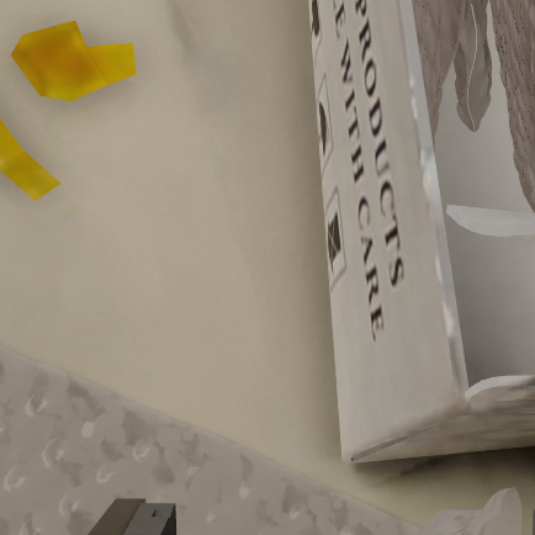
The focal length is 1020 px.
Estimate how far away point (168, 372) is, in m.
0.262
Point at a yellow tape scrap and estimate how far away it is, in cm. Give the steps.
Position in the image: (72, 70)
Opposite edges: (24, 74), (133, 43)
Size in pixels = sqrt((133 - 24)**2 + (74 - 43)**2) = 113 px
Physical size ~ 3.0 cm
Depth = focal length * physical size / size in pixels = 1020 * 3.0 / 113 = 27.1 cm
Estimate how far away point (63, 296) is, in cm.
26.0
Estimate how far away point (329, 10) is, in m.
0.244
